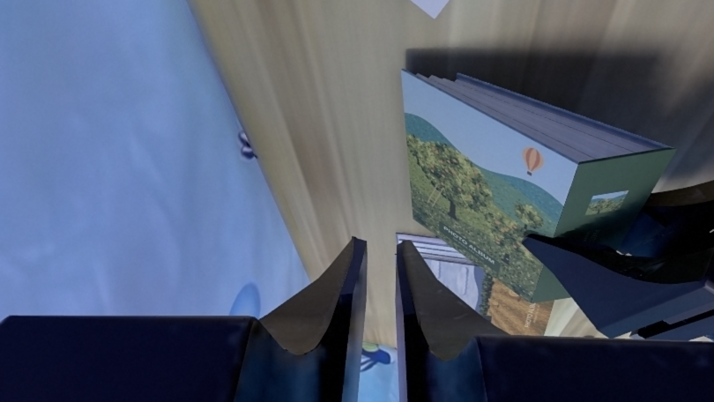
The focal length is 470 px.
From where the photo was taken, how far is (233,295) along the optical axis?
17.35 inches

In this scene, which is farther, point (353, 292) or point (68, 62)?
point (68, 62)

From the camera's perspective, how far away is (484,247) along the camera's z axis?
1.253 ft

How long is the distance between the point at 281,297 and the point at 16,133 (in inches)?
15.01

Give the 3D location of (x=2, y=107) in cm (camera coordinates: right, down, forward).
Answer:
(-14.2, -3.7, 19.6)

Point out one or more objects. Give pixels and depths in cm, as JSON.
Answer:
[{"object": "green garden photo album", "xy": [575, 164], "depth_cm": 24.8}]

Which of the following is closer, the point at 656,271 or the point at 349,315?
the point at 349,315

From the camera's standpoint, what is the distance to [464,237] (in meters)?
0.40

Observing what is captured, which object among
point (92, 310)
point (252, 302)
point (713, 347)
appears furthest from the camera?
point (252, 302)

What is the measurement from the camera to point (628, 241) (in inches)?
12.39

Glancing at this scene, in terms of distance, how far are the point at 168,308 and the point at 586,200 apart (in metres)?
0.28

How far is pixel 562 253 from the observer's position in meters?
0.30

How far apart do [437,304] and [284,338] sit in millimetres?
33

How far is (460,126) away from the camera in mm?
304

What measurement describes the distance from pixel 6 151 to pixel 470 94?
240 millimetres

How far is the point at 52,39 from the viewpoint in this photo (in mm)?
221

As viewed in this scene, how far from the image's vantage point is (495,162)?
0.30 meters

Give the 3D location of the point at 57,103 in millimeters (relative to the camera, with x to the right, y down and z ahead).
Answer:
(-138, -45, 225)
